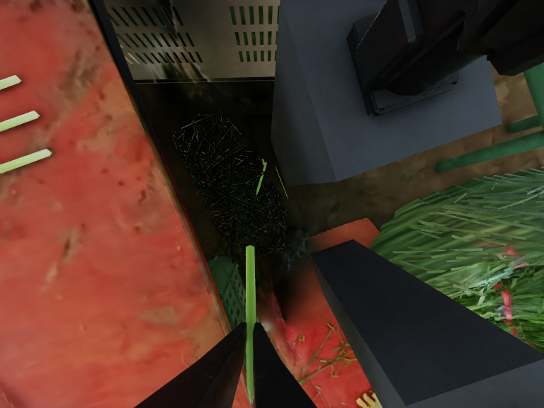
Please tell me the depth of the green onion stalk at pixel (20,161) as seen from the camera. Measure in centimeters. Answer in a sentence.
The camera depth at the green onion stalk at pixel (20,161) is 12.3 cm.
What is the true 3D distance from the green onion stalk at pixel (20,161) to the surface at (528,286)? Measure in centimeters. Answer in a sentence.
The vector from the green onion stalk at pixel (20,161) to the surface at (528,286) has a length of 76.9 cm.
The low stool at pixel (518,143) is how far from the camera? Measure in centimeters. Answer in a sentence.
Measured from the camera, the low stool at pixel (518,143) is 35.2 cm away.
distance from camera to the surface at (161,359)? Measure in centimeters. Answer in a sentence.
By my estimate, the surface at (161,359) is 14.7 cm from the camera.
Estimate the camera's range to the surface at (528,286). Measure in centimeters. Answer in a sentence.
The distance from the camera to the surface at (528,286) is 35.1 cm.
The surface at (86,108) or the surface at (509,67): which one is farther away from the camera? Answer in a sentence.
Between the surface at (86,108) and the surface at (509,67), the greater distance from the camera belongs to the surface at (86,108).
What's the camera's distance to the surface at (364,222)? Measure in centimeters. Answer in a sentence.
The surface at (364,222) is at a depth of 51.8 cm.
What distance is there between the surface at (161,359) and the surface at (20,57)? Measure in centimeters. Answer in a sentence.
The actual distance between the surface at (161,359) and the surface at (20,57) is close to 25.2 cm.
